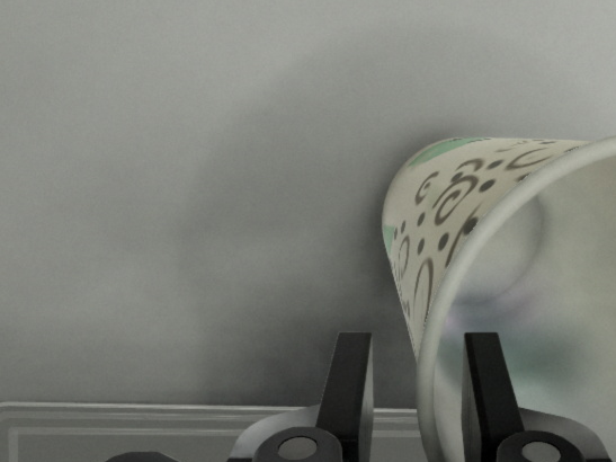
est. distance the surface at (526, 437) to the surface at (595, 365): 9.9cm.
viewer distance to the surface at (48, 116): 20.4cm.
depth at the surface at (295, 67): 20.3cm.
the surface at (371, 303) ↔ the surface at (10, 8) distance: 14.1cm.
